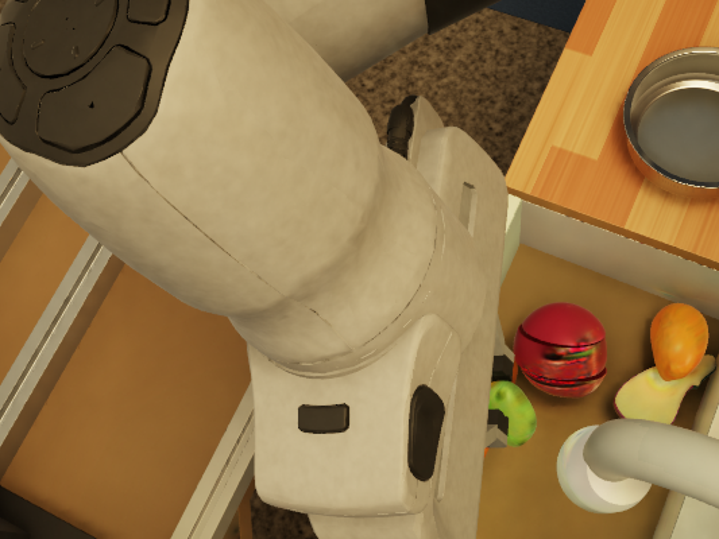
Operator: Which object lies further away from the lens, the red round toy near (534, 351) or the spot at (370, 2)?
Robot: The red round toy near (534, 351)
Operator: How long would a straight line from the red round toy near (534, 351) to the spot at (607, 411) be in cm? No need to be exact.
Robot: 8 cm
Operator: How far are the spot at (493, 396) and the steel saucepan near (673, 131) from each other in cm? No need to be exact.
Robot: 23 cm
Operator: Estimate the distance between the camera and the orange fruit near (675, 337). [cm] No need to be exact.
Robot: 55 cm
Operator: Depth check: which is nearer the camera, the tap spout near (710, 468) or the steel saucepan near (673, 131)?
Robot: The tap spout
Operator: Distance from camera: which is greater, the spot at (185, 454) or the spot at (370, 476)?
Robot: The spot at (185, 454)
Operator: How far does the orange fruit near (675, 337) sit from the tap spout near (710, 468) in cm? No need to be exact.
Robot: 30 cm
